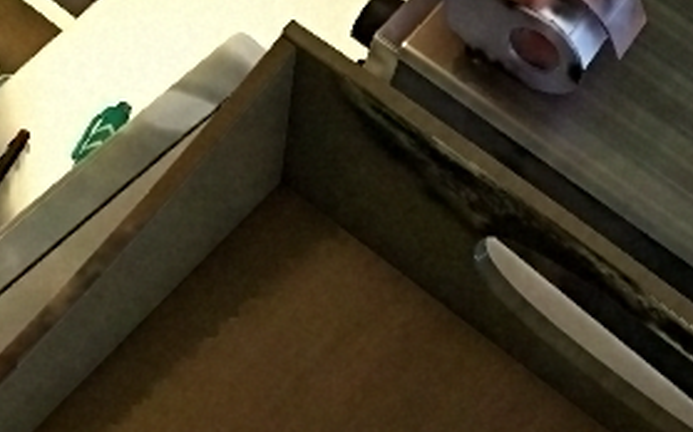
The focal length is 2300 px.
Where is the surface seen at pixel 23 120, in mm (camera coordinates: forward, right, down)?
(1298, -183, -54)

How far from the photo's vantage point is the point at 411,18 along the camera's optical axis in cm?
106.9

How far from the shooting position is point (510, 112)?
1052 mm

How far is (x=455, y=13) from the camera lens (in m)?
1.045

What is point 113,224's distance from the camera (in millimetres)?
923

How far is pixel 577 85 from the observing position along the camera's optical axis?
40.74 inches

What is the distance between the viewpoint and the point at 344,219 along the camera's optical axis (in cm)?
93.3

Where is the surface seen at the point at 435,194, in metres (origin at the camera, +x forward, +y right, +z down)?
(0.903, 0.035, -0.008)

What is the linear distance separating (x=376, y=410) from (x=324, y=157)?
105 mm

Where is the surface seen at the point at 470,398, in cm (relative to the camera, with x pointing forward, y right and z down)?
(90.7, 4.9, 7.2)

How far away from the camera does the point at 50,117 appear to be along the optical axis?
1302 mm

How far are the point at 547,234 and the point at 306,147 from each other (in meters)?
0.108

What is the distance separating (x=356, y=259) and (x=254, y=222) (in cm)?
4.4

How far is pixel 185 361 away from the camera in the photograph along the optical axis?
0.892 m

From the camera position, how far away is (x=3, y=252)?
2.977ft
